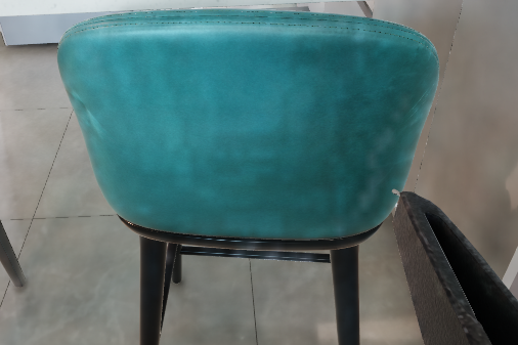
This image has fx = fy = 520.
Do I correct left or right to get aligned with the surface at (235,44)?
Right
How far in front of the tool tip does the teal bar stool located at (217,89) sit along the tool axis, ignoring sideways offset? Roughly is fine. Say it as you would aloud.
Thirty-one centimetres
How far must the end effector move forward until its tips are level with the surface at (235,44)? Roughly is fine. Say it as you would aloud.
Thirty centimetres
